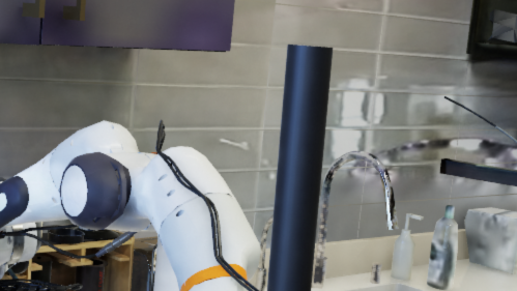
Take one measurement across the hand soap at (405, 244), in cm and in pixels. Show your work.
Real size ≈ 18.3 cm
Endpoints: (398, 279), (412, 214)
Apparent size = √((412 - 398)² + (279 - 214)²) = 66 px
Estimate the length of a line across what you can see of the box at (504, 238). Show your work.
Real size ≈ 19.1 cm
Endpoints: (499, 270), (509, 210)
Apparent size = √((509 - 499)² + (270 - 210)²) = 61 px
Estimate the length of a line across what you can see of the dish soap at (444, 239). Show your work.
Real size ≈ 22.9 cm
Endpoints: (439, 289), (448, 205)
Apparent size = √((448 - 439)² + (289 - 205)²) = 84 px
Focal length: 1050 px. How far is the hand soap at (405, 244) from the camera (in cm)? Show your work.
Distance from the camera = focal length · real size / apparent size = 1050 · 18.3 / 66 = 291.1 cm
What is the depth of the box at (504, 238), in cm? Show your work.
Distance from the camera = focal length · real size / apparent size = 1050 · 19.1 / 61 = 328.8 cm
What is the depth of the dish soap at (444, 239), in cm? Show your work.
Distance from the camera = focal length · real size / apparent size = 1050 · 22.9 / 84 = 286.2 cm
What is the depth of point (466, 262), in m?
3.195
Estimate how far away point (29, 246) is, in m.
1.735
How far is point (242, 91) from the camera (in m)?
2.544
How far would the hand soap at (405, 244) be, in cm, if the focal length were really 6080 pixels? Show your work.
Distance from the camera = focal length · real size / apparent size = 6080 · 18.3 / 66 = 1685.8 cm
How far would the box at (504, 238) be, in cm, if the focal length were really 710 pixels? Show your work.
Distance from the camera = focal length · real size / apparent size = 710 · 19.1 / 61 = 222.3 cm
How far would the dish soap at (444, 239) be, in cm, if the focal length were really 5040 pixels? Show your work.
Distance from the camera = focal length · real size / apparent size = 5040 · 22.9 / 84 = 1374.0 cm
